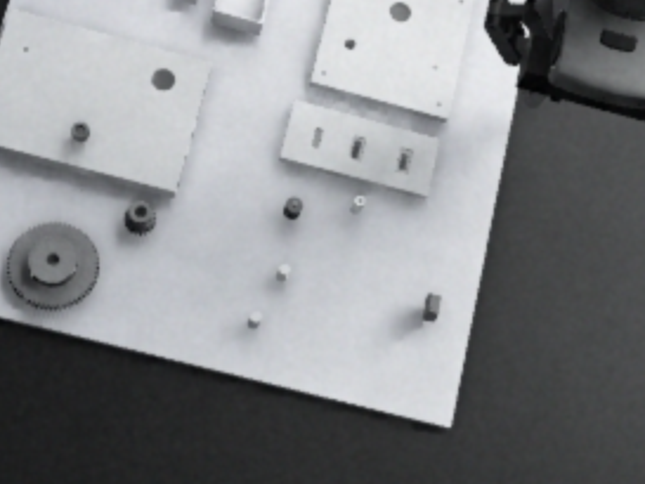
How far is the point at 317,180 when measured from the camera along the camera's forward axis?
104.4cm

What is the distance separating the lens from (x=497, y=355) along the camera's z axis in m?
1.03

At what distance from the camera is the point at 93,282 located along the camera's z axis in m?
0.99

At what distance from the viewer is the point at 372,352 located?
3.325 feet

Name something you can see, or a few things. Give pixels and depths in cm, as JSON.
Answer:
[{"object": "large grey gear", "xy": [62, 242], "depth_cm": 98.4}, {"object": "white task board", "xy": [355, 22], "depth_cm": 107.5}]

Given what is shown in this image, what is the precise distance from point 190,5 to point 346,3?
118 mm

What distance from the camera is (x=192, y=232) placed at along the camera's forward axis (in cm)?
102.0

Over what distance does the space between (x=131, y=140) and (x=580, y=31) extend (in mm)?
354

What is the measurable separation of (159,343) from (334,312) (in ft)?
0.41

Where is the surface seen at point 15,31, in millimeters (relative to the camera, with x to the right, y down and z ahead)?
(-220, -151, 1029)

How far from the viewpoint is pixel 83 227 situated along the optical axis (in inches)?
39.77

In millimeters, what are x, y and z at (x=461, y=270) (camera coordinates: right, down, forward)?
(103, 21, 1040)

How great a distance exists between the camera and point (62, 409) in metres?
0.98

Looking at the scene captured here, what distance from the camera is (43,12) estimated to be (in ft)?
3.45
